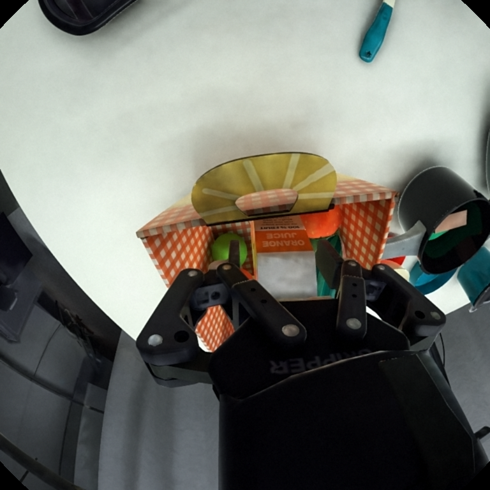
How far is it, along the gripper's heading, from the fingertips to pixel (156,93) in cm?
4.8 centimeters
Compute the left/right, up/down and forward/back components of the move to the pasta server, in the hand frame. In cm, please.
9.0 centimeters to the right / 19.4 centimeters up / 2.3 centimeters forward
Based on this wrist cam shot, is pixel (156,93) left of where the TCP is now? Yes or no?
yes
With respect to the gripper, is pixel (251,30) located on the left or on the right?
left
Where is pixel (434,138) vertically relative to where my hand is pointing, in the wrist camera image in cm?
11.3 centimeters up
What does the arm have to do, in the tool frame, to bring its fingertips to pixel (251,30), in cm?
1.9 centimeters to the left / 18.3 centimeters up / 3.5 centimeters forward
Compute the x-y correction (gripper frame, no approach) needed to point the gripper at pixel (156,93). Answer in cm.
10.3 centimeters to the left / 13.0 centimeters up
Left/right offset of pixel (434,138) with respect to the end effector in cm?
19.9 centimeters to the right
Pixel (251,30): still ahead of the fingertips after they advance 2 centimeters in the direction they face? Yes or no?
yes
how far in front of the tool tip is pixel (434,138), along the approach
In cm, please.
5.2 centimeters
